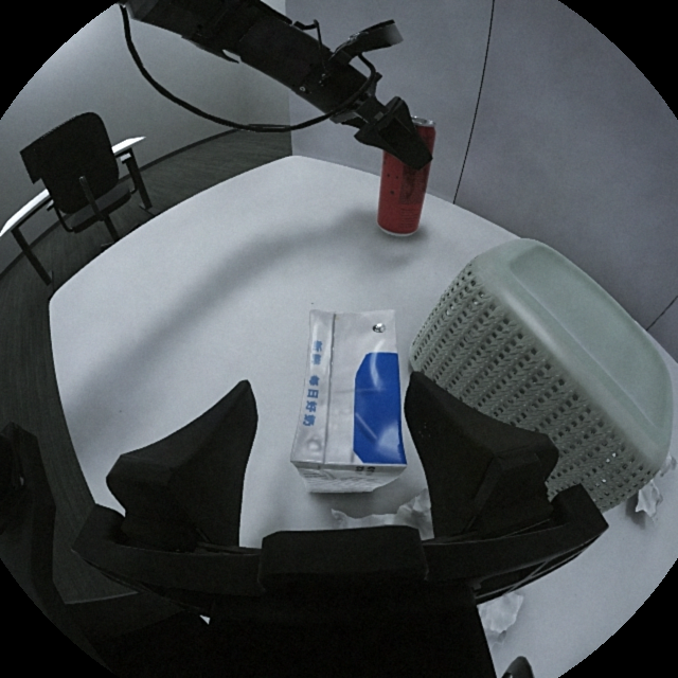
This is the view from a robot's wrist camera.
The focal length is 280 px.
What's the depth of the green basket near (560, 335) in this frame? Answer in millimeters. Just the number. 106
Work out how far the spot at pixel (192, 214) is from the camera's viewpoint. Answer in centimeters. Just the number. 38.4
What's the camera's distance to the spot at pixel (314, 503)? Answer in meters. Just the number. 0.159
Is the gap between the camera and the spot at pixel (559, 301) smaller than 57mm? no
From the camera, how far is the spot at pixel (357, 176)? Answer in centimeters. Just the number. 45.4
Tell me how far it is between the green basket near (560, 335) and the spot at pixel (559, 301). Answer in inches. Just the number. 1.4
